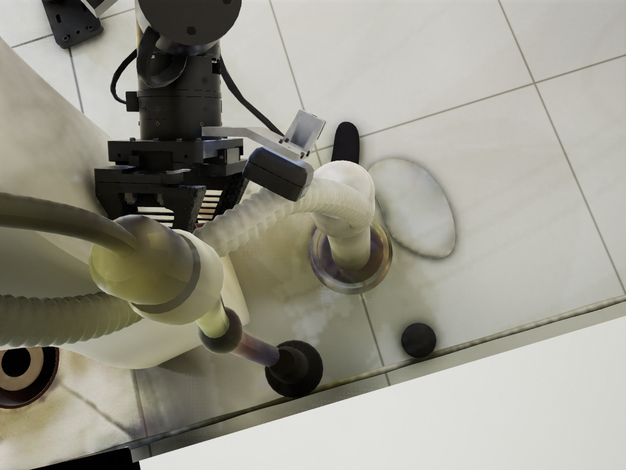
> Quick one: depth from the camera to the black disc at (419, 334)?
Roughly 71.1 centimeters.
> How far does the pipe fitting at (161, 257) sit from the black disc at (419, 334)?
Roughly 48.2 centimeters.
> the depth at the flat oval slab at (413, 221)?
Roughly 76.1 centimeters.
